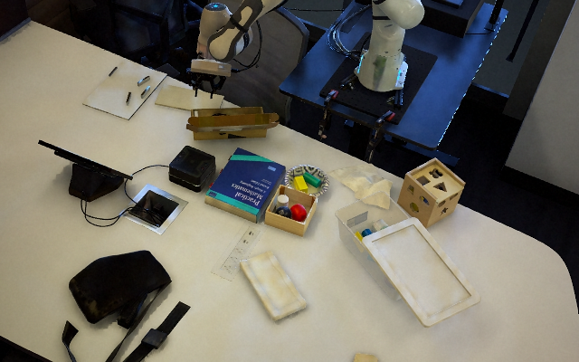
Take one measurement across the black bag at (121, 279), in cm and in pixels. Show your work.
Actual span: about 27.4 cm
Edge pixels: (89, 323), (144, 249)
Span in the image = sqrt((144 - 89)^2 + (323 - 249)^2) = 92 px
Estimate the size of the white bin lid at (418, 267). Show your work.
Actual span: about 33.3 cm
Edge pixels: (388, 227), (455, 315)
Span in the image = sqrt((455 - 388)^2 + (315 - 227)^2) = 111 px
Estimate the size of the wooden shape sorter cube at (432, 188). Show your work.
Actual span: about 19.9 cm
Edge pixels: (410, 215), (449, 169)
Span in the image = sqrt((449 - 410)^2 + (215 - 169)^2) = 60 px
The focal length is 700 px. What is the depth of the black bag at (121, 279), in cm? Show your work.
Depth = focal length * actual span / span in the image = 700 * 27.4 / 92 = 208.5 cm
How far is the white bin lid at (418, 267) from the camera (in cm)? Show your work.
Depth = focal length * actual span / span in the image = 700 * 33.3 / 111 = 210.0 cm
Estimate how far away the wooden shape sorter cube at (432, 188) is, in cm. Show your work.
Depth = focal length * actual span / span in the image = 700 * 19.9 / 60 = 232.2 cm
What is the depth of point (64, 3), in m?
3.511
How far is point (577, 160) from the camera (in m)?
3.307
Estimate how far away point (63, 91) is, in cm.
260.2
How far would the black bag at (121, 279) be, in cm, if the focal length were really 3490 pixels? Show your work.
Depth = focal length * actual span / span in the image = 3490 * 27.4 / 92 = 1039.4 cm
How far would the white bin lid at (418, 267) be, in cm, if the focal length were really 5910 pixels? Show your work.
Depth = focal length * actual span / span in the image = 5910 * 33.3 / 111 = 1773.0 cm
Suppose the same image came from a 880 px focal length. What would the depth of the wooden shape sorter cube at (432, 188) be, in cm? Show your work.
Depth = focal length * actual span / span in the image = 880 * 19.9 / 60 = 291.9 cm
